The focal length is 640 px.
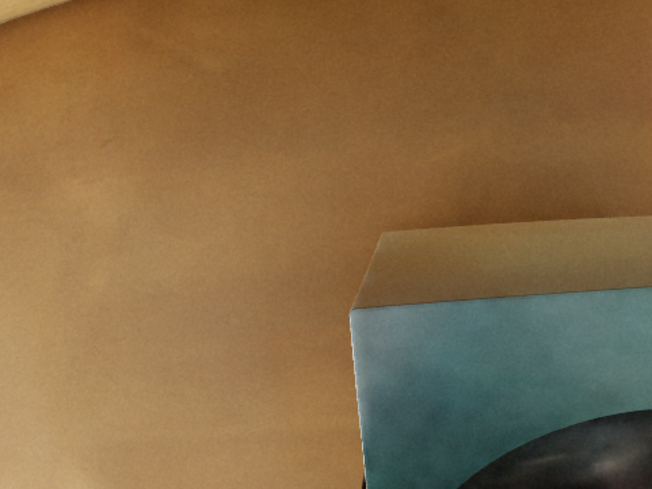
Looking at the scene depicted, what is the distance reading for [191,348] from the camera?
30.1 centimetres

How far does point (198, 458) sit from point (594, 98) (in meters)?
0.258

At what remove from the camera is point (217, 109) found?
28.5cm

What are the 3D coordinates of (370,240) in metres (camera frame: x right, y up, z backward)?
(0.020, 0.002, -0.284)

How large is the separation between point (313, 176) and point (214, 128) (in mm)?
51

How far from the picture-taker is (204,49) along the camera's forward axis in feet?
0.926

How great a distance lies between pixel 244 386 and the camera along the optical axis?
301 mm

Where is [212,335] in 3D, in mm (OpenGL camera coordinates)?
(-55, -42, -299)

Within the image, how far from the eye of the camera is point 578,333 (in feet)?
0.336

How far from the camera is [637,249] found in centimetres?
14.1

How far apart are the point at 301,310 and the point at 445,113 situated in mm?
110

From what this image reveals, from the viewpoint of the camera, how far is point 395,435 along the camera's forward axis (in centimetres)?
10.9

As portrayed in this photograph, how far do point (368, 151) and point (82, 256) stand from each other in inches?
5.83

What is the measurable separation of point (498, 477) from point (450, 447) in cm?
1.2

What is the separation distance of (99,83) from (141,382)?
0.148 m

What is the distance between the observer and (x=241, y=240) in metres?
0.291

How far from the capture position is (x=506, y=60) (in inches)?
10.47

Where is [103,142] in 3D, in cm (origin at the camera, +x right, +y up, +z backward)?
(-10.7, 5.0, -29.4)
